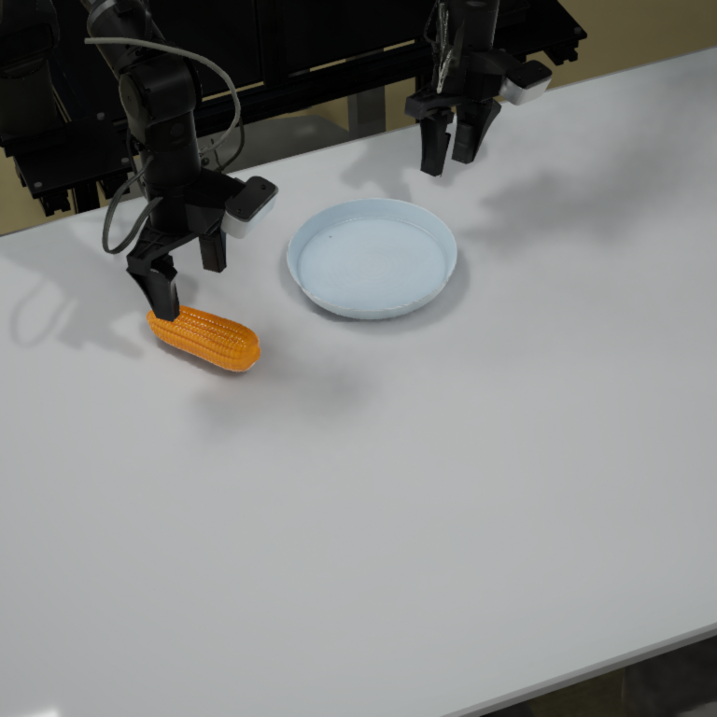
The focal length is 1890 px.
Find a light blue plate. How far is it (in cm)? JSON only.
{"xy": [404, 246], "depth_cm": 201.6}
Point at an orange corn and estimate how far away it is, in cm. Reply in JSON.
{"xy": [238, 348], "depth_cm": 186.3}
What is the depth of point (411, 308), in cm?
193.5
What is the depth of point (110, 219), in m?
1.730
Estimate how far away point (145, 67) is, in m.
1.711
